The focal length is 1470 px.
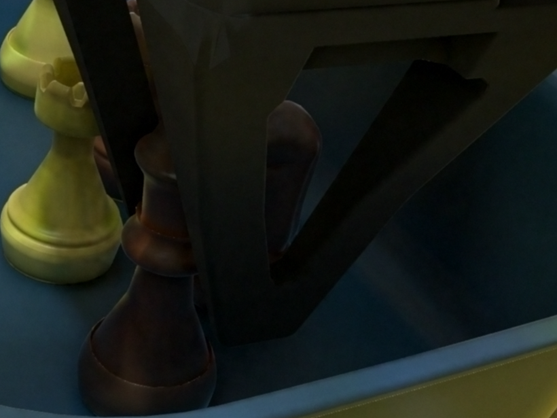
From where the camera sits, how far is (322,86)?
341mm

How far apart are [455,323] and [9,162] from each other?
10.6cm

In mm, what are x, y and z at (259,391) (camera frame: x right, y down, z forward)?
(-4, 35, 281)

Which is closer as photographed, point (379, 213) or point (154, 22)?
point (154, 22)

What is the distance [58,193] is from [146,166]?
0.176 ft

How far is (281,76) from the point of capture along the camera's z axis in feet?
0.627

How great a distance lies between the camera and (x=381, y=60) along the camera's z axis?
21.0 cm

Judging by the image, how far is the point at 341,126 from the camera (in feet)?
1.102

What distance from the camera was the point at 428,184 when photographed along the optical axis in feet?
1.032

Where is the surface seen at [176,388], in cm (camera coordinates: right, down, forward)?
(-1.8, 3.2, 26.1)

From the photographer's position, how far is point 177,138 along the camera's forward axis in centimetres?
20.8

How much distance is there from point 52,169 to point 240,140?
0.098 m

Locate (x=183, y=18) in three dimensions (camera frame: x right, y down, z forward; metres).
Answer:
(-0.012, -0.024, 0.182)

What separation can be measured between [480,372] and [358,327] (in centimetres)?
8.7

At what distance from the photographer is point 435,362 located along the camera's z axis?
20.4cm

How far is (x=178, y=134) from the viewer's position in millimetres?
207

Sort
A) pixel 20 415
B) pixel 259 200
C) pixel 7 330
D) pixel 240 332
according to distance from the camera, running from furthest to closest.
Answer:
pixel 7 330 > pixel 240 332 > pixel 259 200 > pixel 20 415

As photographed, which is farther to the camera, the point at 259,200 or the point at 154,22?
the point at 259,200

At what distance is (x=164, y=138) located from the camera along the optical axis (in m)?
0.241

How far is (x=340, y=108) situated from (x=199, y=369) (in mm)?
92

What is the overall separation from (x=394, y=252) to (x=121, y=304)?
80 millimetres

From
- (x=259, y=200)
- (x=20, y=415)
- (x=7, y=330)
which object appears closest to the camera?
(x=20, y=415)
